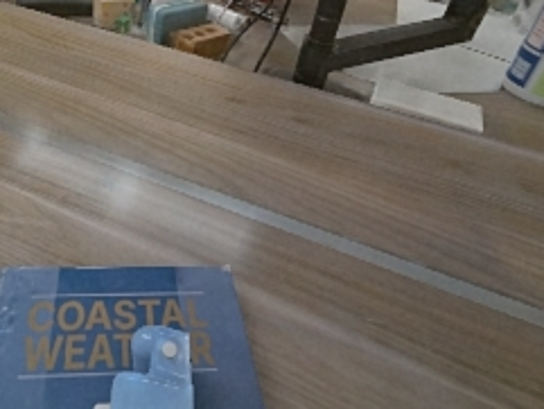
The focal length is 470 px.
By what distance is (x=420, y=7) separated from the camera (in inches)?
45.54

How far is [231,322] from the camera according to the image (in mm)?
317

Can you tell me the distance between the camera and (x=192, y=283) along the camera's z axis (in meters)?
0.329

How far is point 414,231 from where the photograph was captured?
46.1 cm

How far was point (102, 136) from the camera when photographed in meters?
0.448

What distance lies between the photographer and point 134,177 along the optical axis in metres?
0.418

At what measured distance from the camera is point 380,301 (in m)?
0.394

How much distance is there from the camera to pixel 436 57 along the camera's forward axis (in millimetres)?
937

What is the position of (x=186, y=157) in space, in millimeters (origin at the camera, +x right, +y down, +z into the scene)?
(-92, -52, 458)

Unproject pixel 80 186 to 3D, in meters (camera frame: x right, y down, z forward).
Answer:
(-0.176, -0.018, 0.392)

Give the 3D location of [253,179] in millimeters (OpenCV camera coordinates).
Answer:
(-26, -30, 458)

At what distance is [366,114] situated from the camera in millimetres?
598
